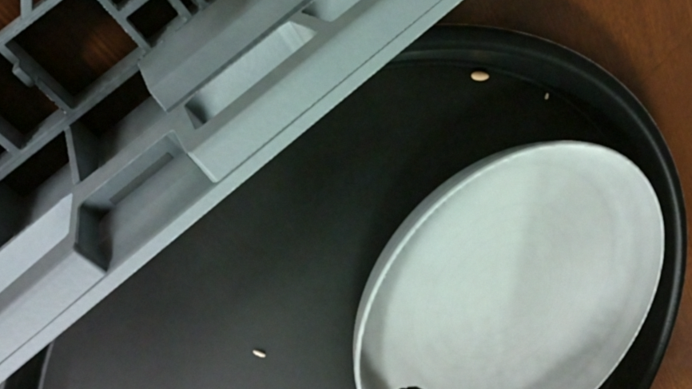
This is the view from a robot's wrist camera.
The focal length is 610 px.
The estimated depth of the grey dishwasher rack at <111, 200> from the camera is 15 cm.
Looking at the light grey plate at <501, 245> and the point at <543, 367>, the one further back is the point at <543, 367>.
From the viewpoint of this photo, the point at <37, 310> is 13 cm away.
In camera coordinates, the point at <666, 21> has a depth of 29 cm.
